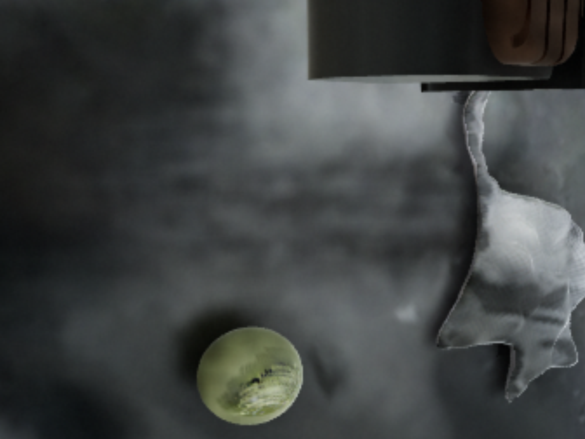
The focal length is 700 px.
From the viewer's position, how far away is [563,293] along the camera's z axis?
160 millimetres

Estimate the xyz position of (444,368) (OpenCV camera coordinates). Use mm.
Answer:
(34, 33, 156)

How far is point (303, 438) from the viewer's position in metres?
0.142

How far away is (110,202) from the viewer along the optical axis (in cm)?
12.0

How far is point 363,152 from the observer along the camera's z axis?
0.142 meters

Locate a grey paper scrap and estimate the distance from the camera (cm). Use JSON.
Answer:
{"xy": [514, 283], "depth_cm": 15.3}

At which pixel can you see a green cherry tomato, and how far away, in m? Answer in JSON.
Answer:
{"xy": [249, 380], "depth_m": 0.117}

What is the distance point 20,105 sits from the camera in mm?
112

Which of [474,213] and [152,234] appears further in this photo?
[474,213]

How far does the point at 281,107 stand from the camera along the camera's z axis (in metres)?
0.133

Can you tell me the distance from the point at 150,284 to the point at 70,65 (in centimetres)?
4.0

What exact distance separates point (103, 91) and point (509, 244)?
9.1 cm

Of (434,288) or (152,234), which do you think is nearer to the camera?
(152,234)

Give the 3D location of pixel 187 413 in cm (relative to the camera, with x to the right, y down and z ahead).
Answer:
(-2.0, 3.6, 13.0)

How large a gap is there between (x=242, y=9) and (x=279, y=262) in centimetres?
4.8

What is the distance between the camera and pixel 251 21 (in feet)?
0.422

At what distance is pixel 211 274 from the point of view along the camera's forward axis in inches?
5.10

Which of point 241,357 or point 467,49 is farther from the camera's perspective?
point 241,357

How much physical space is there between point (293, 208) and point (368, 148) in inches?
0.80
